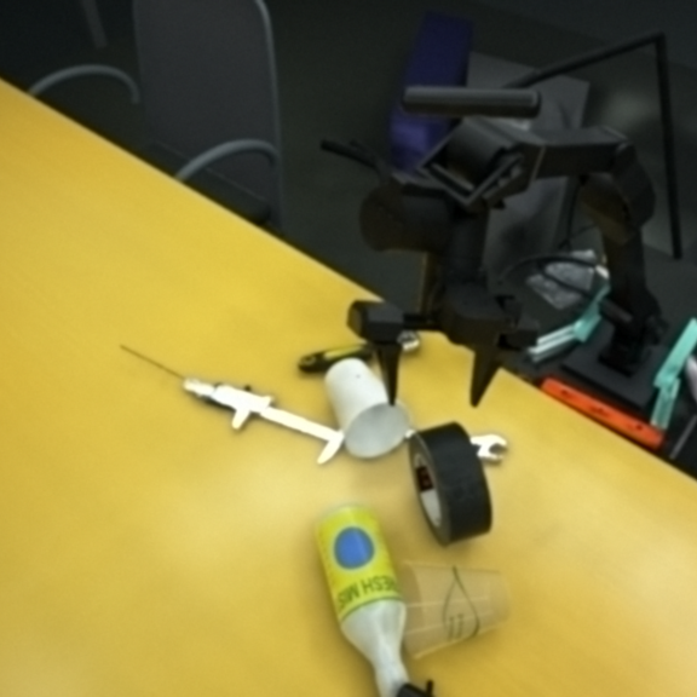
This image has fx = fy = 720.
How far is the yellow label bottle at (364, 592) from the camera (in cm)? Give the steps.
Real span ≈ 18.9 cm
Edge pixels: (336, 506), (398, 691)
Span in the image = sqrt((398 - 336)^2 + (691 - 506)^2) = 195 px
Depth = focal length * real span / span in the image = 720 * 18.9 / 195 = 69.8 cm
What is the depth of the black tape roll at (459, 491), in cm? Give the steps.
Real span ≈ 12.2 cm
Edge pixels: (434, 426), (467, 540)
Span in the image = sqrt((467 - 434)^2 + (540 - 426)^2) = 119 px
Depth = focal length * real span / span in the image = 720 * 12.2 / 119 = 73.8 cm
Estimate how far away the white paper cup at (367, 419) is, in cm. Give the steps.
Real span ≈ 12.6 cm
Edge pixels: (325, 377), (395, 447)
Span in the image = sqrt((395 - 325)^2 + (447 - 377)^2) = 99 px
Depth = focal length * real span / span in the image = 720 * 12.6 / 99 = 91.6 cm
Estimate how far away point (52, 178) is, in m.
1.305
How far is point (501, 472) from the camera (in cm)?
86.6
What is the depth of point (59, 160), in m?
1.348
